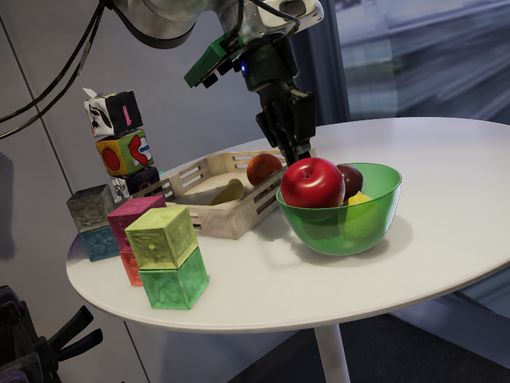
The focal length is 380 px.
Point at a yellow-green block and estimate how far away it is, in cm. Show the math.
Pixel: (147, 237)
Edges: (131, 248), (194, 230)
Apparent size = sqrt((194 - 131)**2 + (248 - 230)**2) = 66 px
True size ~ 7.4 cm
Depth = focal length * true size / apparent size = 380 * 7.4 / 66 = 42.6 cm
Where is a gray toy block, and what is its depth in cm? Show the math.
Pixel: (84, 203)
Edges: (71, 215), (114, 201)
Apparent size = sqrt((114 - 71)**2 + (215 - 201)**2) = 45 px
True size ~ 7.4 cm
Depth = focal length * true size / apparent size = 380 * 7.4 / 45 = 62.5 cm
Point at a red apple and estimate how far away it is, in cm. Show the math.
Pixel: (319, 176)
Edges: (281, 183), (344, 183)
Apparent size = 344 - 281 = 63 px
True size ~ 7.2 cm
Depth = focal length * true size / apparent size = 380 * 7.2 / 63 = 43.4 cm
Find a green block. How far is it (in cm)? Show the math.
Pixel: (185, 282)
Edges: (147, 296), (206, 272)
Apparent size = sqrt((206 - 147)**2 + (296 - 272)**2) = 64 px
True size ~ 7.4 cm
Depth = focal length * true size / apparent size = 380 * 7.4 / 64 = 43.9 cm
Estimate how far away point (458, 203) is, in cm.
53.1
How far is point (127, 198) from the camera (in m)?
0.740
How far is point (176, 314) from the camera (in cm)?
43.7
